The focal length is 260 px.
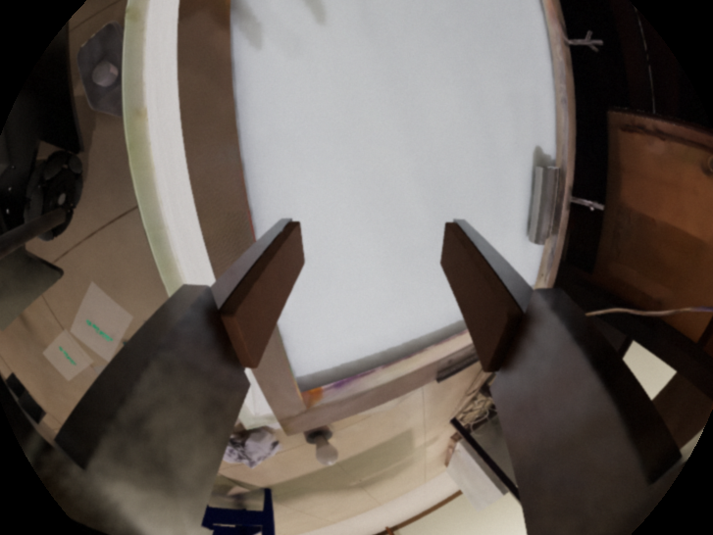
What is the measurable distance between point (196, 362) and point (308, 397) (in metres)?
0.281

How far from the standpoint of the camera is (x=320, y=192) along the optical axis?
0.205 meters

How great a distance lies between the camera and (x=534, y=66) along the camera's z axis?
0.228m

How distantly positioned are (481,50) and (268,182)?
27.0cm

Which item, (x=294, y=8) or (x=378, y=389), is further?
(x=378, y=389)

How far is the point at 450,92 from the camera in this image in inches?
8.20

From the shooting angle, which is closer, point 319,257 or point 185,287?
point 185,287

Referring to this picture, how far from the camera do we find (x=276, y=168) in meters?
0.184

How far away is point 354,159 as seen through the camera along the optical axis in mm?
204

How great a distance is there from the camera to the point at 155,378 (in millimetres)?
23

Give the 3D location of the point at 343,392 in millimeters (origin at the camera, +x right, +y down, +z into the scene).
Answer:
(-15, 144, 280)

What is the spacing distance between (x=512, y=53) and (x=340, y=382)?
0.469 m

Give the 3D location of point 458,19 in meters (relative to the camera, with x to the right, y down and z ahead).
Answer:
(0.107, -0.263, 0.174)

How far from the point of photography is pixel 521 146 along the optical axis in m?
0.270

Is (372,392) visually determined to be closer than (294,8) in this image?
No

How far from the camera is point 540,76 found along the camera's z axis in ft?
0.784

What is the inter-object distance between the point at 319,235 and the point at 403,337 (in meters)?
0.171
